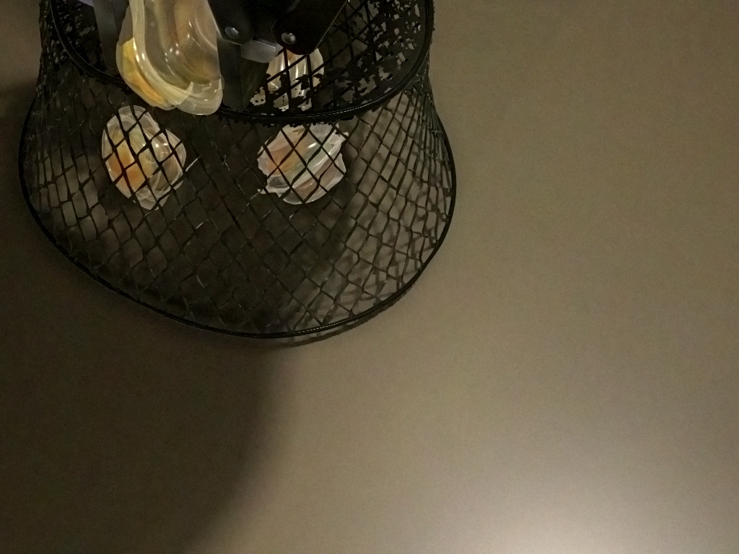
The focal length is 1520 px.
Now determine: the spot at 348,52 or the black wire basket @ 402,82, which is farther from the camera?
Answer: the spot at 348,52
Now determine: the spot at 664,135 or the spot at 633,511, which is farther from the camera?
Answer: the spot at 664,135
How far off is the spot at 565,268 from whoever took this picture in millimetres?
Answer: 668 mm
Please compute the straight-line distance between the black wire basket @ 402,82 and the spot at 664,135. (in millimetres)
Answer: 182 mm
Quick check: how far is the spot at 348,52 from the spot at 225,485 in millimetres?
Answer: 228 mm
